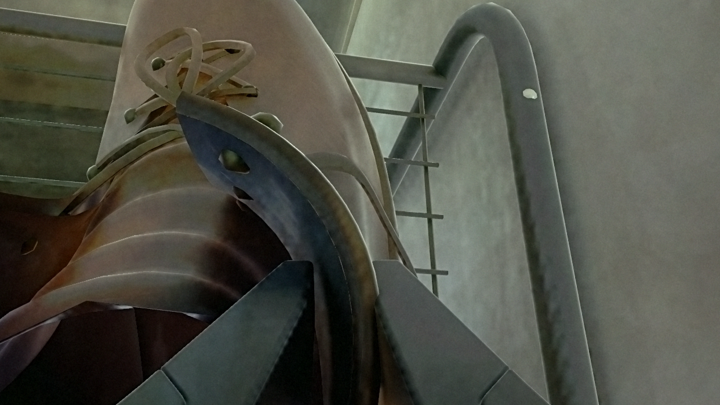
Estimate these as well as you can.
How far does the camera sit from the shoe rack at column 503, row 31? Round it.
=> 0.28 m
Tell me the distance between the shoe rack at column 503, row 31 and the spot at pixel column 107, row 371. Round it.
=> 0.19 m
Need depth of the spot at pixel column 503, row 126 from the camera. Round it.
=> 0.32 m
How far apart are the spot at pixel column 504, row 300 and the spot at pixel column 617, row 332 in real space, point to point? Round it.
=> 0.08 m
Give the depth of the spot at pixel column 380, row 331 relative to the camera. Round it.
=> 0.08 m
